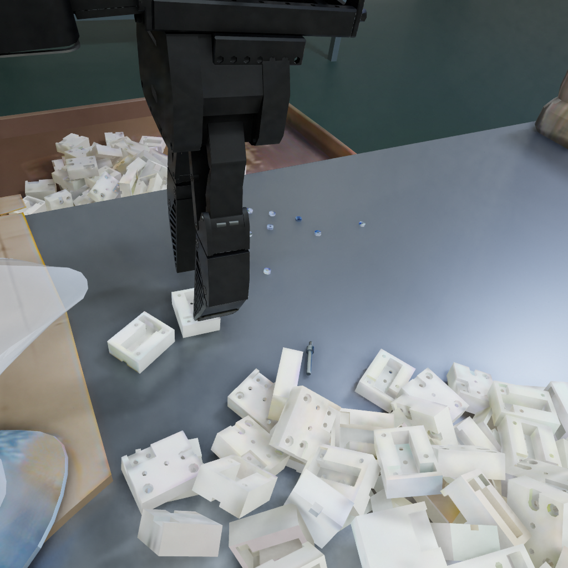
> which one closer to camera, the white block seen at (163,450) or pixel (514,261)?
white block seen at (163,450)
> At what distance from the camera does pixel (173,195) appear, in inches?
12.7
> Would you say pixel (511,143) sits under 45 inches away from the camera? True or false?
True.
> Note to self: check how much farther pixel (322,193) is from the camera than pixel (162,395). Measure in inches.
7.6
